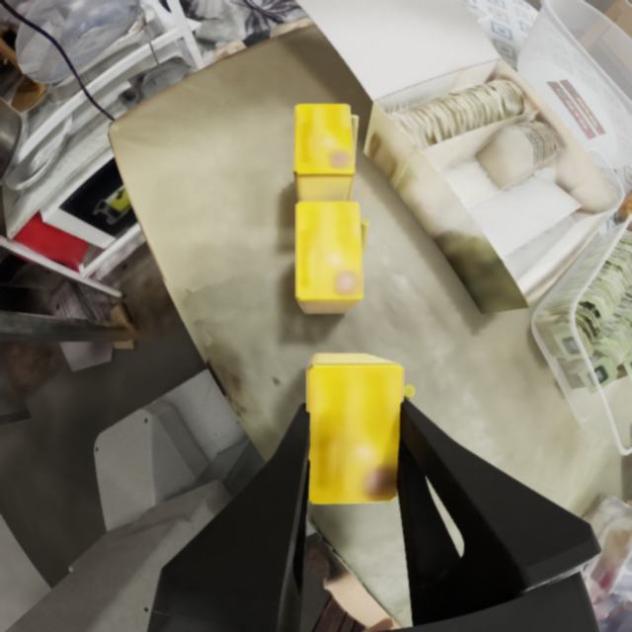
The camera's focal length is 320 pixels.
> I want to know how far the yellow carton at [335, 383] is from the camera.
9.6 cm
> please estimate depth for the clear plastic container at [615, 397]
21.0 cm
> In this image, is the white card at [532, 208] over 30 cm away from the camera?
No
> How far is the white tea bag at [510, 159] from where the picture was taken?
20.4 cm
